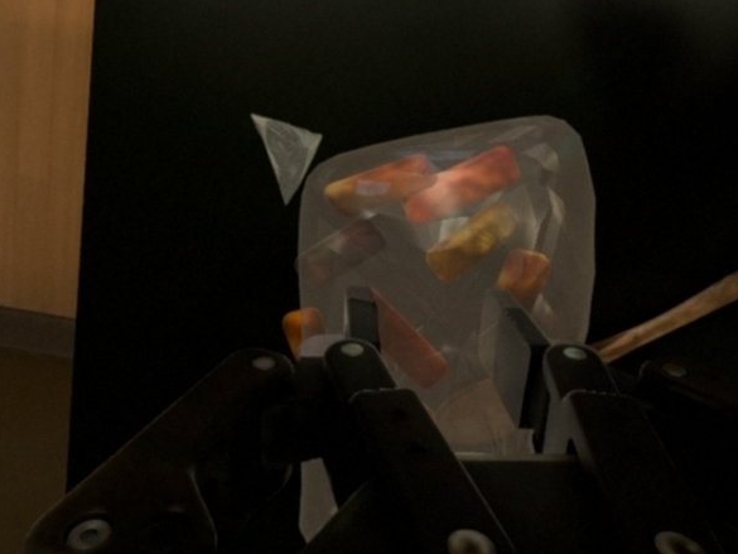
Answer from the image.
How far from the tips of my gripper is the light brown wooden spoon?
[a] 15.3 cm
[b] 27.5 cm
[b] 27.5 cm
